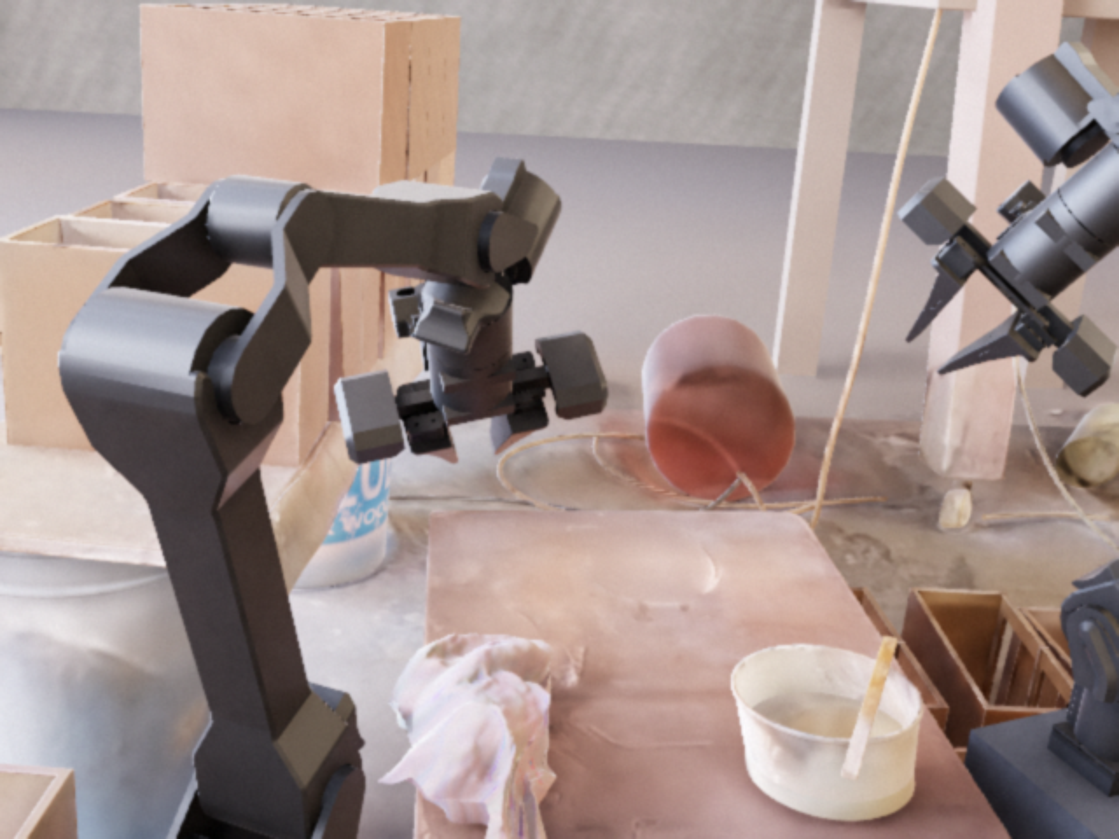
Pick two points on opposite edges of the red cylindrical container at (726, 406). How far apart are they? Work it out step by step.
Real span ≈ 25.7 cm
Edges: (645, 412), (788, 402)
Span in the image = √((788 − 645)² + (412 − 402)²) = 143 px
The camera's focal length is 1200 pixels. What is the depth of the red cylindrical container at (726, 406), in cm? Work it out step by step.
Depth = focal length × real span / span in the image = 1200 × 25.7 / 143 = 215.7 cm
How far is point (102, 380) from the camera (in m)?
0.473
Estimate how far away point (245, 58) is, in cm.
136.2
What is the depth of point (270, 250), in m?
0.522
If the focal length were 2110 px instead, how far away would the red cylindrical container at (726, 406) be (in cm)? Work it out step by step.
Depth = focal length × real span / span in the image = 2110 × 25.7 / 143 = 379.2 cm
